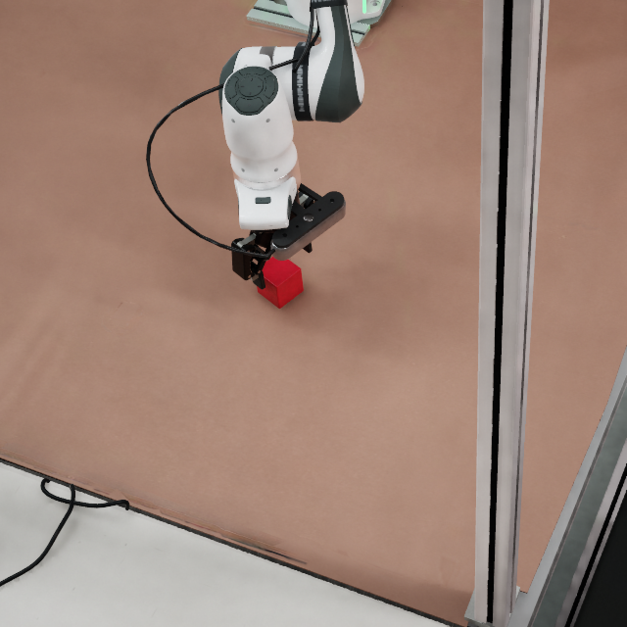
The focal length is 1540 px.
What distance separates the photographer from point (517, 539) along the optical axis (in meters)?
1.75

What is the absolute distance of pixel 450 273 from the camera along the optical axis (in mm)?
2226

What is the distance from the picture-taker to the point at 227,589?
6.328 feet

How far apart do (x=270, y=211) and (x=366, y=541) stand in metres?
0.44

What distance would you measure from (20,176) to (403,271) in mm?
638

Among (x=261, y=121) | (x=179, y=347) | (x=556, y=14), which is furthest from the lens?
(x=556, y=14)

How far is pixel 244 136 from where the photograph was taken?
1.94 metres

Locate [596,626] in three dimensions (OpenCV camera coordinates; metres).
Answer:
(0.372, 0.412, 2.028)

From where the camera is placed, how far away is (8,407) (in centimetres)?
213.0

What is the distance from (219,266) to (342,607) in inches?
23.33

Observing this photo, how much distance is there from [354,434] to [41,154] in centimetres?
74.9

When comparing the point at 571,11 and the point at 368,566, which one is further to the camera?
the point at 571,11

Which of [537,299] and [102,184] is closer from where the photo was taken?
[537,299]

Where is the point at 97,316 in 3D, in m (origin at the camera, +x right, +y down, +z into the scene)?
(-0.312, 0.005, 2.223)

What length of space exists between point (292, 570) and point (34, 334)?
54.7cm

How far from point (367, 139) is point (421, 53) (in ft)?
0.71

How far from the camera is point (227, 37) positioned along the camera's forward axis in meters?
2.60

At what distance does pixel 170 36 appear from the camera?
260.9cm

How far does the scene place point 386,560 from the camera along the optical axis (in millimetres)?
1931

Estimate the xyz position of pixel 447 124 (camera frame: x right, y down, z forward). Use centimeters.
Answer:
(21.0, -29.7, 242.3)

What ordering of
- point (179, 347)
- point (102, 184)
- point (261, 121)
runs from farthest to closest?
point (102, 184), point (179, 347), point (261, 121)

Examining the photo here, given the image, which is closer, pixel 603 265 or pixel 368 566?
pixel 368 566

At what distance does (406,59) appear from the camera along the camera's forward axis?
8.298 ft
